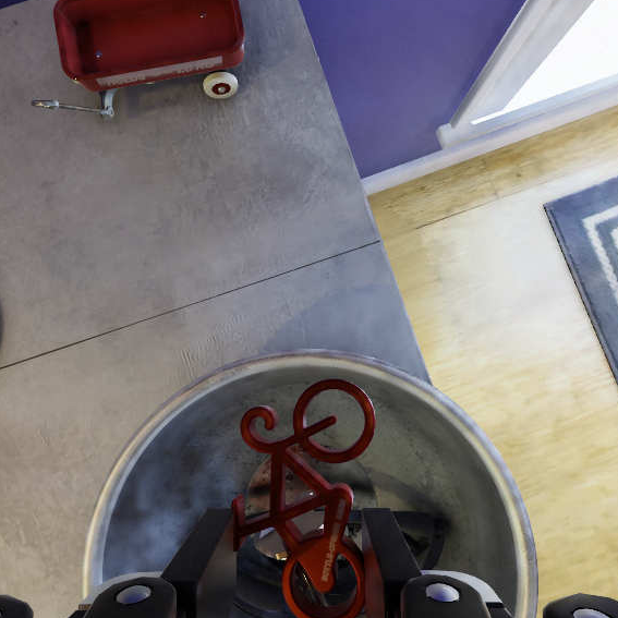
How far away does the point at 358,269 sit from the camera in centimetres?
26.9

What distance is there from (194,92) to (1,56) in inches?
5.00

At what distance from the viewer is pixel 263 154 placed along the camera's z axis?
0.276 m

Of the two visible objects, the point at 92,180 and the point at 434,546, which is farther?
the point at 92,180

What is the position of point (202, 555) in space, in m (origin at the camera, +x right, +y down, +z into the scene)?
(-0.020, 0.046, 0.078)

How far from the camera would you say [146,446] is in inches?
7.44

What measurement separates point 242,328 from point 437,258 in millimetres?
853

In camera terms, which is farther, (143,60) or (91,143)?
(91,143)

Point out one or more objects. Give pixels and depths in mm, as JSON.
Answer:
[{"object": "red key chain", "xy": [306, 546], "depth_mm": 97}, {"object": "red toy wagon", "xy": [120, 49], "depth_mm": 255}]

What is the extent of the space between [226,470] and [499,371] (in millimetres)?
911

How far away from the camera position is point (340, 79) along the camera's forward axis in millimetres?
557

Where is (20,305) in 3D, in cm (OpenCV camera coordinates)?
(-18.0, -0.2, 26.9)

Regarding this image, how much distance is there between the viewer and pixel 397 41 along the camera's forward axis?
52.5 centimetres

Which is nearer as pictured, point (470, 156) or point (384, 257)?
point (384, 257)

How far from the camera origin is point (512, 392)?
1004 millimetres

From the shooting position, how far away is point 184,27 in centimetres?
25.6

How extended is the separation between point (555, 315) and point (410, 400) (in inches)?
38.30

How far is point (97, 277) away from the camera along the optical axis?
10.64 inches
